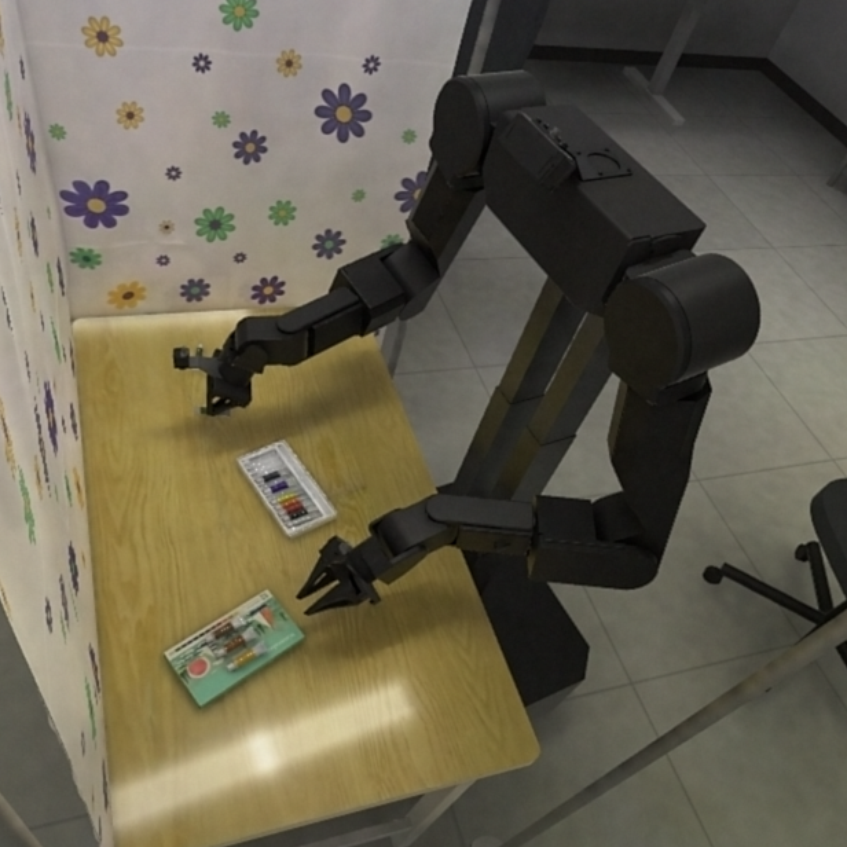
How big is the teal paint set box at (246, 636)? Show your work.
Physical span ≈ 18.3 cm
Edges: (181, 681), (284, 611)
Apparent span = √((284 − 181)² + (681 − 611)²) = 125 px
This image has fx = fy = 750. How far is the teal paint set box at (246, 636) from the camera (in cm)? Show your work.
Depth = focal length × physical span ÷ apparent span = 750 × 18.3 ÷ 125 = 109.8 cm
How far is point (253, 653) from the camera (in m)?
1.09
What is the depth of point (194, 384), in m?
1.43
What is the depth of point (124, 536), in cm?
120.6
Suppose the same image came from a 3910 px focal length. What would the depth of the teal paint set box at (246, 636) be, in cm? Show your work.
Depth = focal length × physical span ÷ apparent span = 3910 × 18.3 ÷ 125 = 572.4 cm
